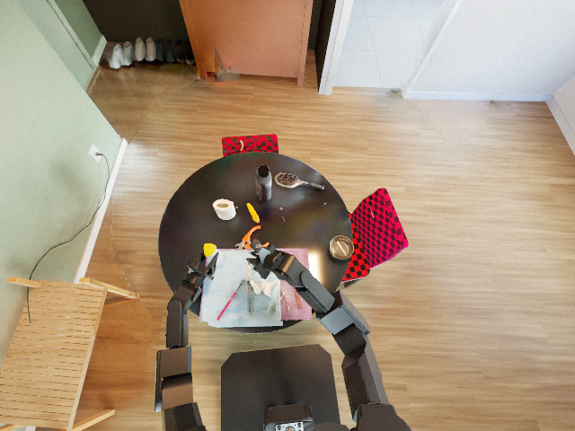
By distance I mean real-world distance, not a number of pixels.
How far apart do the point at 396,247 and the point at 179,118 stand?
2.163 metres

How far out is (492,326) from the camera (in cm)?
187.4

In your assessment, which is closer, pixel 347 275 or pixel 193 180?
pixel 193 180

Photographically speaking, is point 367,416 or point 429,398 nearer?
point 367,416

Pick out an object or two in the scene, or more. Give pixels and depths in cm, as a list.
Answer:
- white toilet paper roll [226,206]: 121.6 cm
- black flask [262,195]: 126.1 cm
- light blue towel [216,293]: 113.2 cm
- round brown container [346,247]: 122.8 cm
- purple cutting mat [293,306]: 113.0 cm

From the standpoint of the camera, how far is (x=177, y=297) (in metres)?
0.962

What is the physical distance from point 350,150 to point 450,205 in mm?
937

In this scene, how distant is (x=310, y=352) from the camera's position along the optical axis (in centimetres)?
152.8

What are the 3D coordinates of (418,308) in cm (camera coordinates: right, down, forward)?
(90.5, 64.4, 189.6)

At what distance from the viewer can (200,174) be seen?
1366 millimetres

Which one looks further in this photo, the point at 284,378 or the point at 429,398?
the point at 429,398

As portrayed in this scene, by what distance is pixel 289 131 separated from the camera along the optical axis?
2470 millimetres

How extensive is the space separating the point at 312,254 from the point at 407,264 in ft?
3.686

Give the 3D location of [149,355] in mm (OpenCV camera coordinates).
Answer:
(-854, 865, 1694)

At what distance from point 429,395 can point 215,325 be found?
4.820 feet

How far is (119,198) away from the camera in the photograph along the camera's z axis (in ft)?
6.929

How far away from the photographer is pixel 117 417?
1560 mm

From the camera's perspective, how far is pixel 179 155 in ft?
7.552
